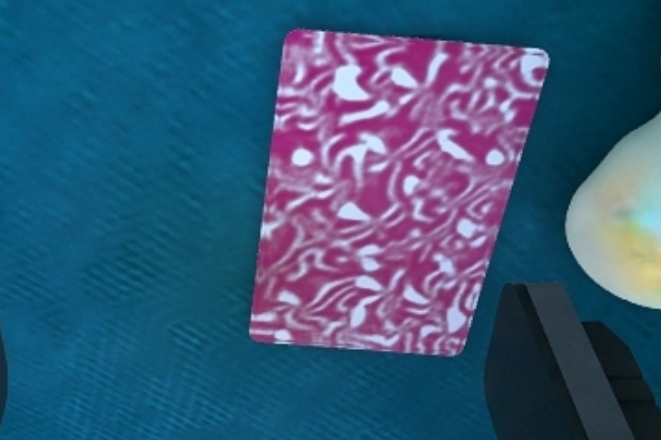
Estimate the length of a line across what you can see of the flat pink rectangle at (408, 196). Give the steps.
Actual size ≈ 5.7 cm
Endpoints: (267, 180), (505, 207)
Size in the image = √((505 − 267)² + (207 − 180)²) = 240 px
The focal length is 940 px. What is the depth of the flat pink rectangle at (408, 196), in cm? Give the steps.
Depth = focal length × actual size / size in the image = 940 × 5.7 / 240 = 22.3 cm
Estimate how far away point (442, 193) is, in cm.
22.0
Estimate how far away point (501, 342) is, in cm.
13.0
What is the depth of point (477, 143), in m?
0.212
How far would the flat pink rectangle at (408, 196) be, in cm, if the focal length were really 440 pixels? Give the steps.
Depth = focal length × actual size / size in the image = 440 × 5.7 / 240 = 10.4 cm
